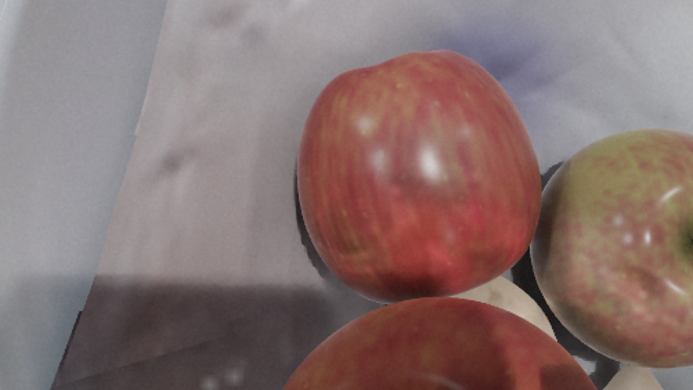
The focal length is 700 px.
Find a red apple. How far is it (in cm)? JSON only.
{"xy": [422, 173], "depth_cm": 18.4}
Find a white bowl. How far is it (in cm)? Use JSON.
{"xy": [57, 156], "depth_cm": 17.0}
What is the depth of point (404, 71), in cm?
19.5
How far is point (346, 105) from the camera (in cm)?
19.3
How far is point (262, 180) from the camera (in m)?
0.224
